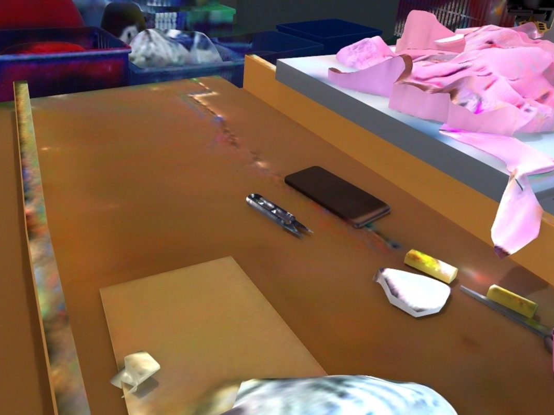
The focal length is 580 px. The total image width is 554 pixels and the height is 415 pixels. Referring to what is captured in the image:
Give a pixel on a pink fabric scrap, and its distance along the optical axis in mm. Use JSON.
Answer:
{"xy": [519, 158], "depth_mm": 721}

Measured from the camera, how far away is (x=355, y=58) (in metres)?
1.05

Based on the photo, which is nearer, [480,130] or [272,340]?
[272,340]

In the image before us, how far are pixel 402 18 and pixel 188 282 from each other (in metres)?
1.48

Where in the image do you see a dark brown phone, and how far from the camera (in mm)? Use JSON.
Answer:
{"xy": [334, 193], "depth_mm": 798}

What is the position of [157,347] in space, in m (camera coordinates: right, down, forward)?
(-0.106, 0.124, 0.508)

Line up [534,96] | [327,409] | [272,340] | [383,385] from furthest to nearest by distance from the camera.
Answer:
1. [534,96]
2. [272,340]
3. [383,385]
4. [327,409]

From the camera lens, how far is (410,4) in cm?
177.4

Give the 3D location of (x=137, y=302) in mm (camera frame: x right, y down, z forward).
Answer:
(-136, 93, 560)

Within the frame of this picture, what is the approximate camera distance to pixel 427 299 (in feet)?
1.95

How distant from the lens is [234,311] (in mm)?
561

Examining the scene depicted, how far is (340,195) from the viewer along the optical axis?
79.4 cm

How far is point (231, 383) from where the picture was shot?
479mm

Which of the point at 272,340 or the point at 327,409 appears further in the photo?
the point at 272,340

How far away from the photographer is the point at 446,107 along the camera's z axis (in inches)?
32.09

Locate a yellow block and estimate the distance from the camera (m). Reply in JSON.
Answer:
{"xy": [515, 299], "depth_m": 0.598}

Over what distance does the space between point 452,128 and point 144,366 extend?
542 millimetres

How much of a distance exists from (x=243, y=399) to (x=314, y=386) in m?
0.06

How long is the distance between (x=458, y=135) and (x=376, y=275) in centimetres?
26.5

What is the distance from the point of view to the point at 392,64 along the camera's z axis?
88.9 cm
